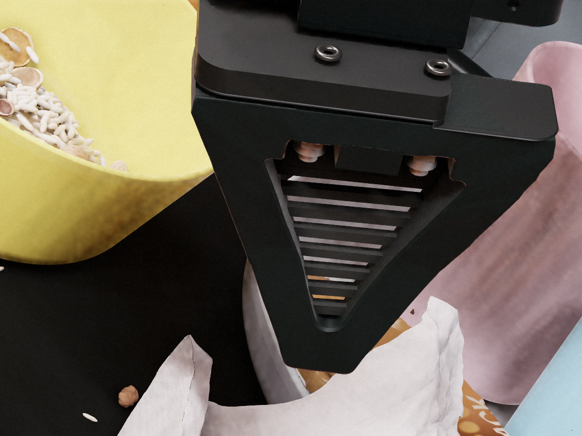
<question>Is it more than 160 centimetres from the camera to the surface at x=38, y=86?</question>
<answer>No</answer>
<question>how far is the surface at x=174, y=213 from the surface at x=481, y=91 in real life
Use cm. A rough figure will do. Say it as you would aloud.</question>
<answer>Twenty-six centimetres</answer>
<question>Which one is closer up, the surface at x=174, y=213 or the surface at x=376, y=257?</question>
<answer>The surface at x=376, y=257</answer>
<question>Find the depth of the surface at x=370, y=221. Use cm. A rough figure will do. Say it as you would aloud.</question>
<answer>Fifty-two centimetres</answer>
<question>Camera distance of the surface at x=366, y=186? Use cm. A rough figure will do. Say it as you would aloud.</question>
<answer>Eighty centimetres</answer>
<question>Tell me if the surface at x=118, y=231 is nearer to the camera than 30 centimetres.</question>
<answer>No</answer>
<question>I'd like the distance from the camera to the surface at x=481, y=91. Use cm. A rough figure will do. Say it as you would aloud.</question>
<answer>Fifty centimetres</answer>
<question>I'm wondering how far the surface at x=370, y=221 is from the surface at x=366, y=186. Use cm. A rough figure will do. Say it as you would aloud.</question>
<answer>Twenty-seven centimetres</answer>
